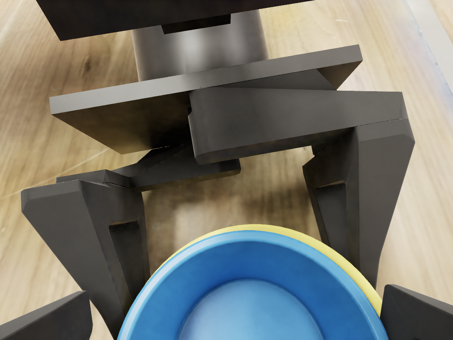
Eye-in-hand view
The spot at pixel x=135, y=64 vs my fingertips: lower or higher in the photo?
higher

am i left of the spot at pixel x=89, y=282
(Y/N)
N

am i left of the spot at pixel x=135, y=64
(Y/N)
N

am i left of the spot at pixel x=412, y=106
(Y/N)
Y

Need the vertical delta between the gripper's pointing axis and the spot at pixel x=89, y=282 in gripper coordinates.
up by 0.5 centimeters

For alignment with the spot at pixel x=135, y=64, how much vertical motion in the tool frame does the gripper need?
up by 8.3 centimeters

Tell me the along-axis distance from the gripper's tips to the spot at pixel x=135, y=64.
16.6 centimeters

